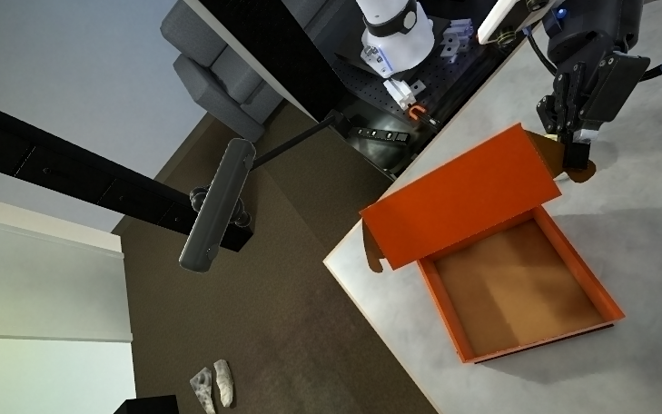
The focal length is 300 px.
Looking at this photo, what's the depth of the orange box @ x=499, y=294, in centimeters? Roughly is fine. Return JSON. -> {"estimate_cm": 54}
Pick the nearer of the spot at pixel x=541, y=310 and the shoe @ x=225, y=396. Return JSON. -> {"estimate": "spot at pixel x=541, y=310"}
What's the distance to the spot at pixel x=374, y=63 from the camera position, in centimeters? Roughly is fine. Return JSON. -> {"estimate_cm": 87}
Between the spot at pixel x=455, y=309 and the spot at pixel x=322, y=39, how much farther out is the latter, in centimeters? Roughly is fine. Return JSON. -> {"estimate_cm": 65}
